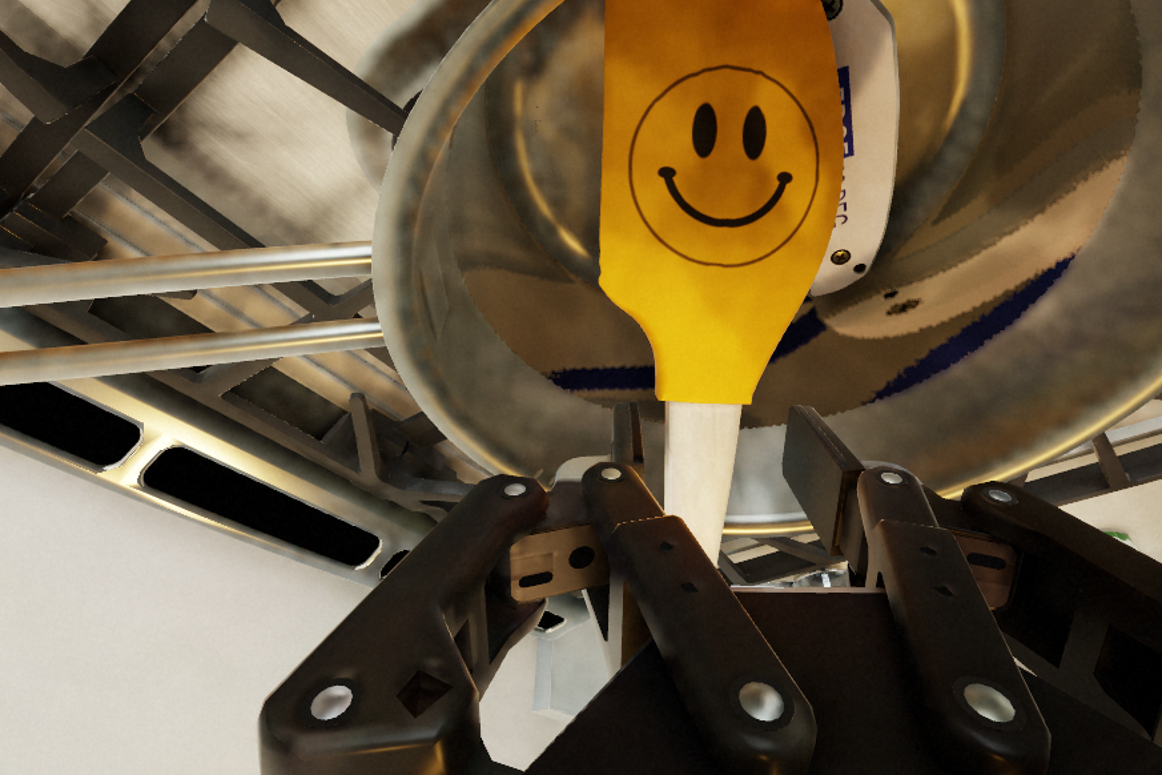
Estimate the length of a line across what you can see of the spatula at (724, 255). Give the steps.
Real span ≈ 5.8 cm
Edge pixels: (600, 252), (822, 258)
Apparent span = √((822 - 600)² + (258 - 252)²) = 222 px
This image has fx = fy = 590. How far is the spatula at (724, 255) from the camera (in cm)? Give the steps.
Distance from the camera = focal length × real span / apparent span = 590 × 5.8 / 222 = 15.4 cm
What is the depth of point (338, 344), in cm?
13.2
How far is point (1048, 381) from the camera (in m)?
0.156
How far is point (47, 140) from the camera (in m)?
0.233
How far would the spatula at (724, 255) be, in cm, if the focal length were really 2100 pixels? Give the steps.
Distance from the camera = focal length × real span / apparent span = 2100 × 5.8 / 222 = 54.9 cm
